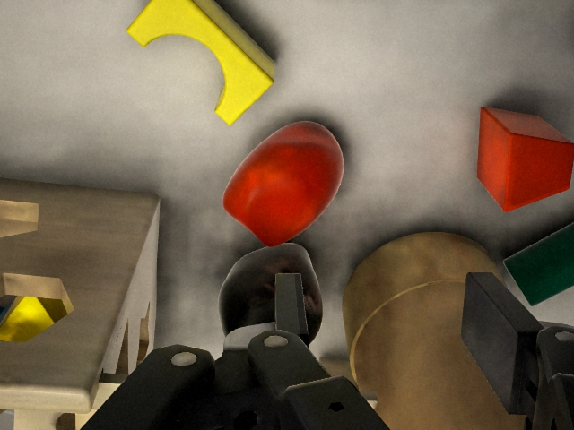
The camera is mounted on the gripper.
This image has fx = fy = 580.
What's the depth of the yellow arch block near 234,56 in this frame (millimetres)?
248 mm.
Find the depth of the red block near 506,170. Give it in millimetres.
271 mm.
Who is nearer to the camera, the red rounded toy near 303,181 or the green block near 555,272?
The red rounded toy.
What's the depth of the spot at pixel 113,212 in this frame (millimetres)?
288 mm.
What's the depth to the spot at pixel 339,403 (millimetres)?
93 mm.
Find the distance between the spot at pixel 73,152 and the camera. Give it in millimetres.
300 mm.
